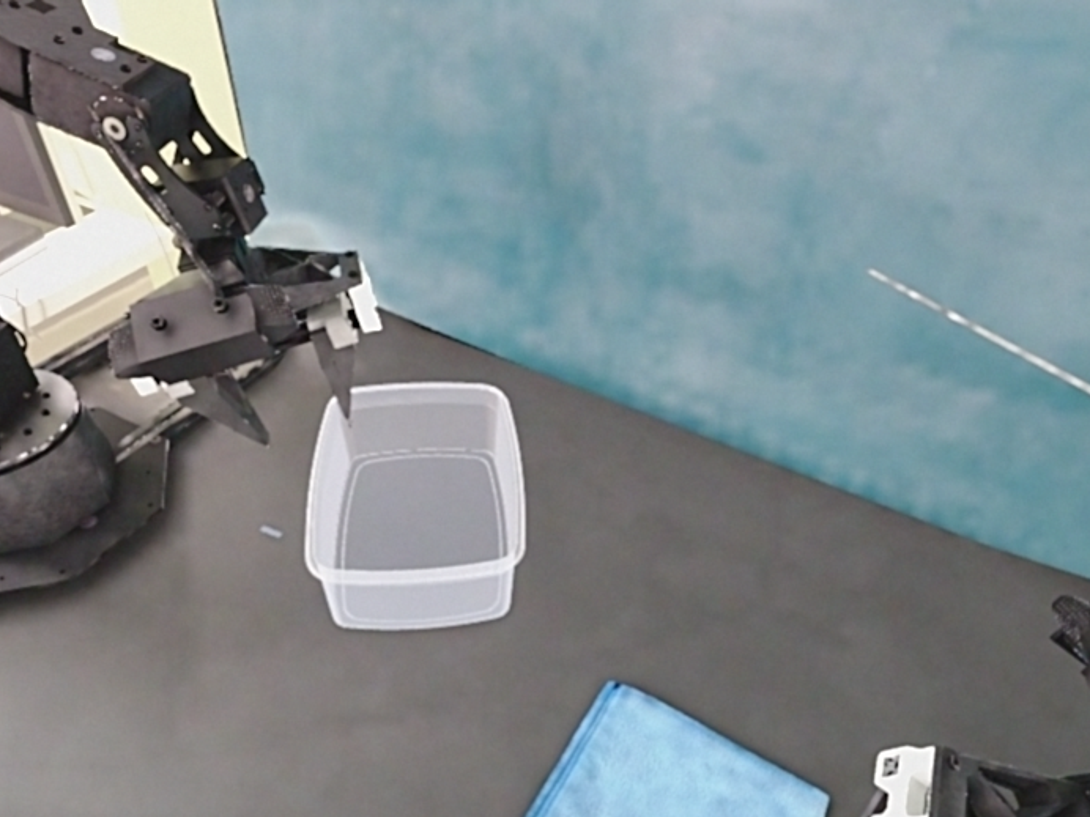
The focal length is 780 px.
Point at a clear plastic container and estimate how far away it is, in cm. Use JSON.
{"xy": [381, 526], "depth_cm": 64.7}
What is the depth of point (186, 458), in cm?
69.3
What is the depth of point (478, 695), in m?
0.542
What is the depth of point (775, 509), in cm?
68.9
